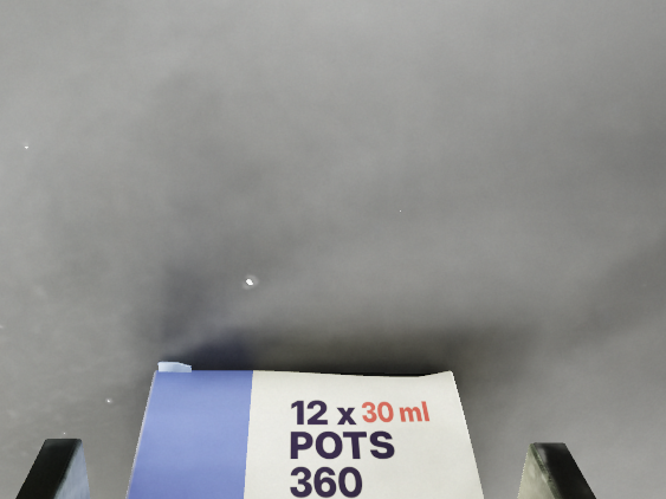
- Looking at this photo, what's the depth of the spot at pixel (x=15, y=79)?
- Looks like 4.2 in.
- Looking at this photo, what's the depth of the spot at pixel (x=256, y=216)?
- Looks like 5.1 in.
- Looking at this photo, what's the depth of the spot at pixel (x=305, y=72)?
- Looks like 4.3 in.
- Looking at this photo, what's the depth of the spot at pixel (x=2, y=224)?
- Looks like 5.0 in.
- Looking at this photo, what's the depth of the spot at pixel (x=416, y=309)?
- Looks like 5.8 in.
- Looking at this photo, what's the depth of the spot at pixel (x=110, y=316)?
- Looks like 5.7 in.
